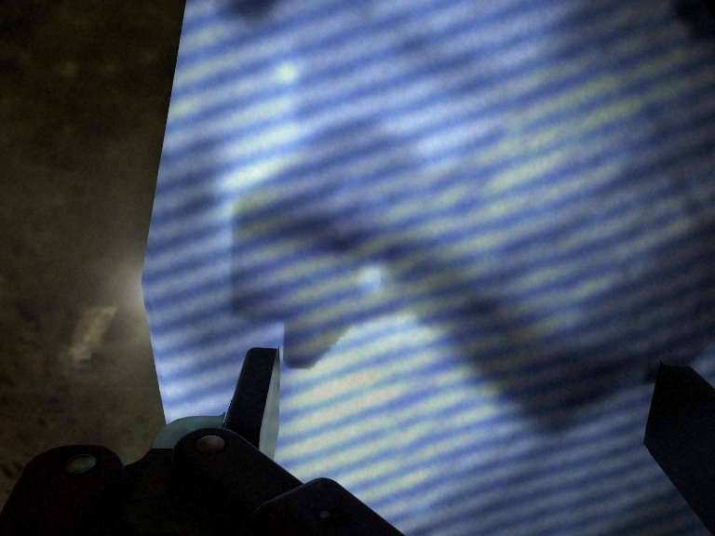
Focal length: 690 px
pixel 498,284 z-depth - 169 millimetres
pixel 441,52 z-depth - 157 millimetres
pixel 189,56 z-depth - 158 millimetres
pixel 512,249 z-depth - 166 millimetres
